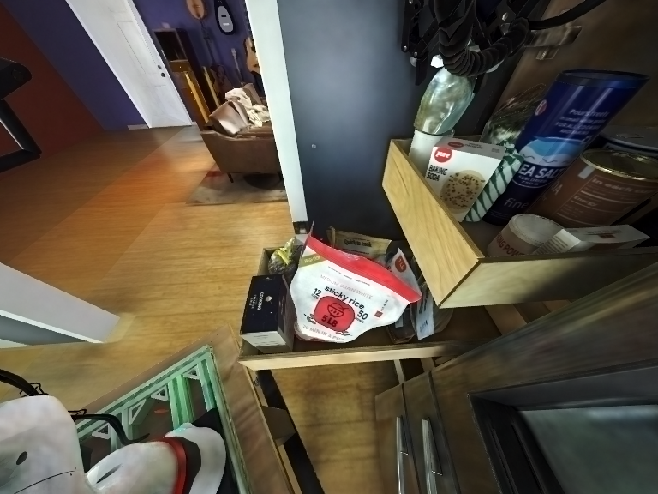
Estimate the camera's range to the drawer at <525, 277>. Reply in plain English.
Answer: Close to 21.2 cm.
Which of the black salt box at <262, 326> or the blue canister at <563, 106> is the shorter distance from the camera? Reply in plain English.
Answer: The closer one is the blue canister.
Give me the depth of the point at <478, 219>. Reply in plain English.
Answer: 34.4 cm, roughly.
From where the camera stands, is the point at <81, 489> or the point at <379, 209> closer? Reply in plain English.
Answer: Should be the point at <81, 489>.
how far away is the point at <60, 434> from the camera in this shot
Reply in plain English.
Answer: About 21.4 cm.
